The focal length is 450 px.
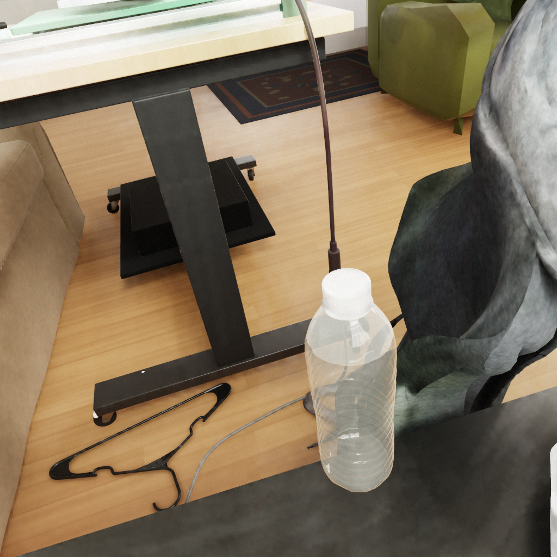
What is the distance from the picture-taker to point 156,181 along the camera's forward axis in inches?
62.29

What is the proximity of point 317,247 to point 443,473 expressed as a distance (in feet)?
3.76

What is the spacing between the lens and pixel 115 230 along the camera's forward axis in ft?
5.83

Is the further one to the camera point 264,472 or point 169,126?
point 264,472

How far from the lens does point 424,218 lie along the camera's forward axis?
0.54m

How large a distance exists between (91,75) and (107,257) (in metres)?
1.11

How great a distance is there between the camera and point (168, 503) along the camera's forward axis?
0.85 metres

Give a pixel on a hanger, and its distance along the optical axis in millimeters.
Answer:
[58,470], 940 millimeters

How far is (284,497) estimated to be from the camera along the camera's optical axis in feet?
1.23

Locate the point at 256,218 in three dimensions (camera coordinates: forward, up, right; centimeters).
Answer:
(146.1, 19.6, -7.2)

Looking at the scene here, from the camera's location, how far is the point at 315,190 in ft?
5.97

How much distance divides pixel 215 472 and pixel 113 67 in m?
0.74

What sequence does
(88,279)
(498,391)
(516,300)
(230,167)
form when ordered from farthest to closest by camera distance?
1. (230,167)
2. (88,279)
3. (498,391)
4. (516,300)

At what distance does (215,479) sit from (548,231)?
2.681 ft

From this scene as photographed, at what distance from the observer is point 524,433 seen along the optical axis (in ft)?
1.28

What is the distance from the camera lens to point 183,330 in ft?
4.08

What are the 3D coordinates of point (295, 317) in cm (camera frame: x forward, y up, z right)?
(122.5, -10.7, 4.5)

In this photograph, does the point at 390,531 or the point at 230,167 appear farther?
the point at 230,167

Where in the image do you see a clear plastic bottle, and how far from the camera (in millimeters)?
[346,404], 294 millimeters
